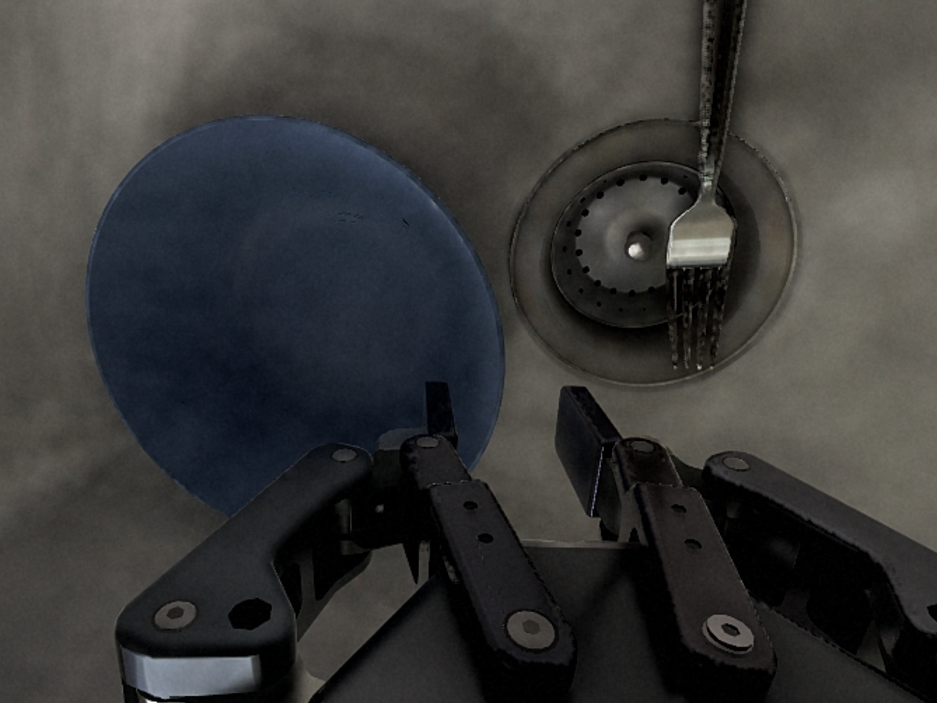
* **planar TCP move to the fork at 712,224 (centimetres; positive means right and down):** +10, -4
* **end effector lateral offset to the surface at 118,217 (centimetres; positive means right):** -14
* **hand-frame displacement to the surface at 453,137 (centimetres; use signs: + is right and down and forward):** -1, -8, +11
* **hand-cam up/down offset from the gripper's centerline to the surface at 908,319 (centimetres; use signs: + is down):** -1
